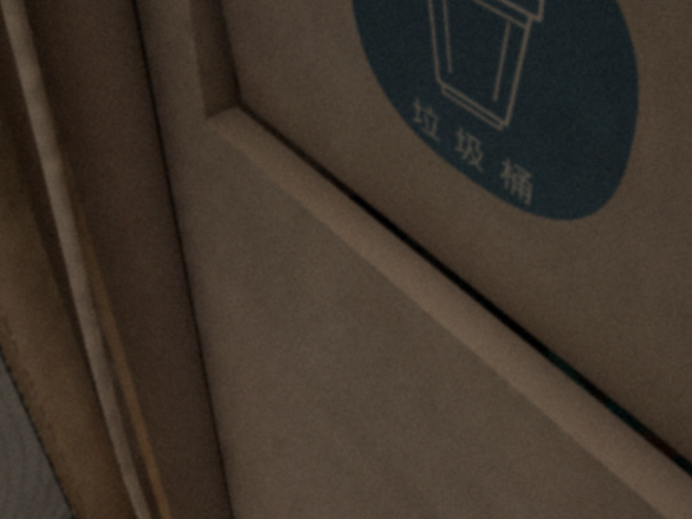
1. From the camera, how far is the surface at (145, 355)?
From the viewpoint of this photo, the surface at (145, 355) is 532mm away.
2. The surface at (84, 429) or the long thin strip located at (19, 26), farther from camera?
Comparing the long thin strip located at (19, 26) and the surface at (84, 429), the more distant object is the surface at (84, 429).
3. Does the surface at (469, 210) lie beyond 200mm of the camera? Write 1 for yes and 0 for no.
1
4. Guess how far the surface at (303, 222) is from the lens.
The distance from the camera to the surface at (303, 222) is 356mm.
5. depth of the surface at (116, 200)
The range from the camera to the surface at (116, 200) is 448mm.
6. Which is at a greater distance from the camera, the surface at (168, 402) or the surface at (506, 306)?
Of the two, the surface at (168, 402) and the surface at (506, 306), the farther is the surface at (168, 402).
7. Give the 3D distance separating the surface at (116, 200) and the long thin strip located at (19, 26).
A string stretched from the surface at (116, 200) to the long thin strip located at (19, 26) would measure 125mm.
